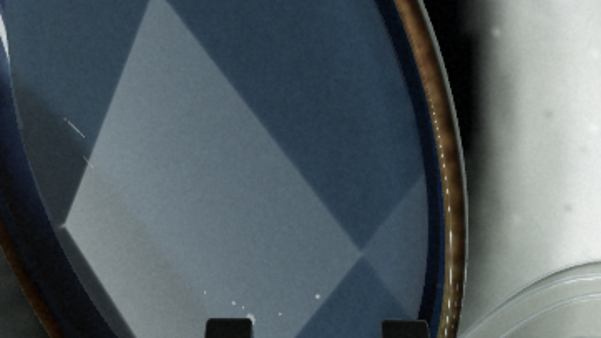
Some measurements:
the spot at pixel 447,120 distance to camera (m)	0.177
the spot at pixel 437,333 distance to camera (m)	0.199
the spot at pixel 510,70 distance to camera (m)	0.193
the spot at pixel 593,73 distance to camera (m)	0.181
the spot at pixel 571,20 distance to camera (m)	0.180
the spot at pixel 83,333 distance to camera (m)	0.332
